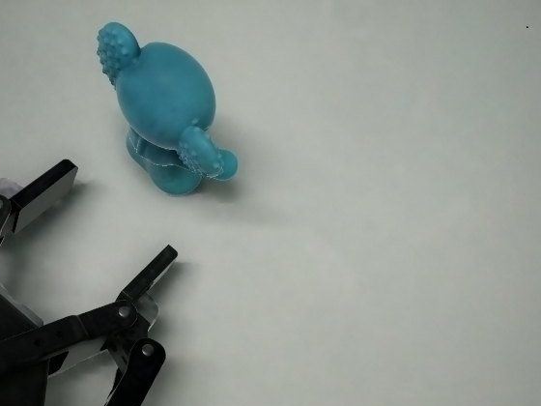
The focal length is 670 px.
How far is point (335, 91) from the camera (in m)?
0.361
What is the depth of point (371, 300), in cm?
33.8
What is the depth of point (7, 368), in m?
0.241
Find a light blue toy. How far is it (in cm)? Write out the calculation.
Pixel: (158, 117)
Endpoints: (123, 116), (212, 86)
Span in the image = √((212 − 123)² + (116 − 86)²) = 94 px
Physical span ≈ 3.9 cm
Depth = focal length × physical span / span in the image = 670 × 3.9 / 94 = 27.8 cm
